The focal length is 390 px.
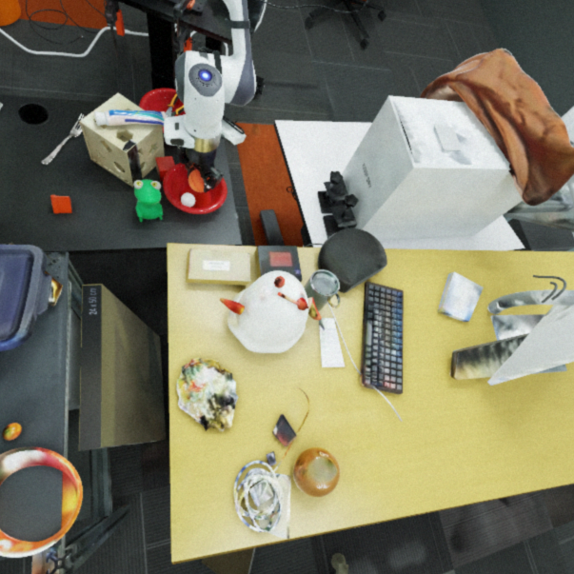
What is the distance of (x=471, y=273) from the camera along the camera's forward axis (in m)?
1.303

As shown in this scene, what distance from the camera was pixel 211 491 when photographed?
2.841 feet

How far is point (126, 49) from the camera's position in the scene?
2340mm

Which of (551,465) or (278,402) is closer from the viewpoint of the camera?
(278,402)

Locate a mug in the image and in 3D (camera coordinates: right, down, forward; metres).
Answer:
(321, 285), at (0.095, 0.001, 1.009)

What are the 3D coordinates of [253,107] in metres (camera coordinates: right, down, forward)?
(-0.181, -1.054, 2.402)

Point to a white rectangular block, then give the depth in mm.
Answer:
(463, 306), 1214 mm

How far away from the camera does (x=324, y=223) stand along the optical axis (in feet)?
4.497

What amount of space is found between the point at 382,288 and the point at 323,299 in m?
0.252

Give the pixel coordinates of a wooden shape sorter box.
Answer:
(136, 161)

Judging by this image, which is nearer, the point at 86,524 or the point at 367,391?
the point at 367,391

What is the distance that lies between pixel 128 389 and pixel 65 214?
0.524m

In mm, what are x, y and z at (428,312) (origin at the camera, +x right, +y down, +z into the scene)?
(455, 88, 1198)

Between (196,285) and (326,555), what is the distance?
4.112 feet

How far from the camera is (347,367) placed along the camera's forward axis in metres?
1.061

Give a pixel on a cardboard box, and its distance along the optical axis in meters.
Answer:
[135,369], 1.296 meters

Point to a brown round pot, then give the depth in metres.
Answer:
(321, 480), 0.848 metres

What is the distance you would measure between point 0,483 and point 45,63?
2.193 meters

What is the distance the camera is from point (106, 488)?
1.179 metres

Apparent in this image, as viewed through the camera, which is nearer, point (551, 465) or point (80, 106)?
point (551, 465)

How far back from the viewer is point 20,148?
44.25 inches

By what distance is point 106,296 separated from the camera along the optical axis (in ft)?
3.664
